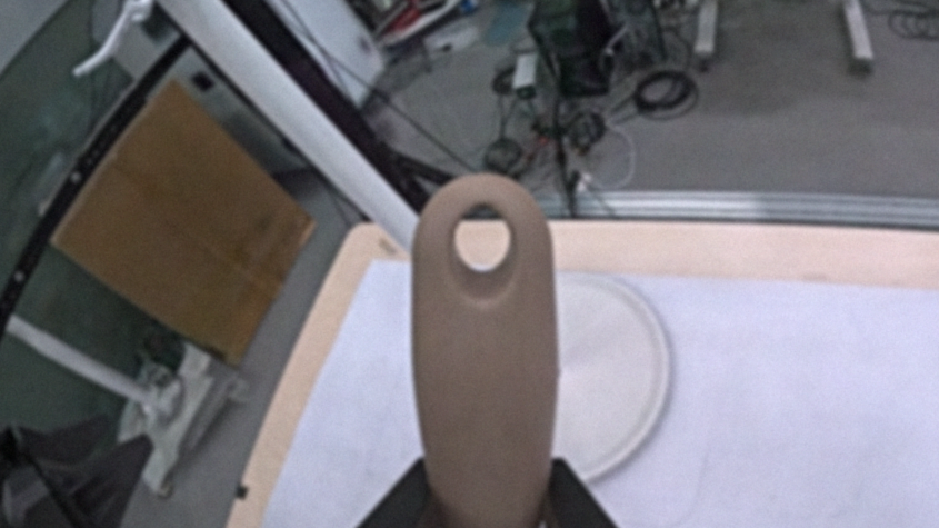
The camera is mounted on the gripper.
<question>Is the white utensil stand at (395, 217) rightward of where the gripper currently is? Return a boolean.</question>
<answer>False</answer>
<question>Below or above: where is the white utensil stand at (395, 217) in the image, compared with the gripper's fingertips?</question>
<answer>Above</answer>
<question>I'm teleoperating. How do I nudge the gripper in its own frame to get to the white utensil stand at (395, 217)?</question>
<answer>52 mm left, 14 mm up, 162 mm forward</answer>
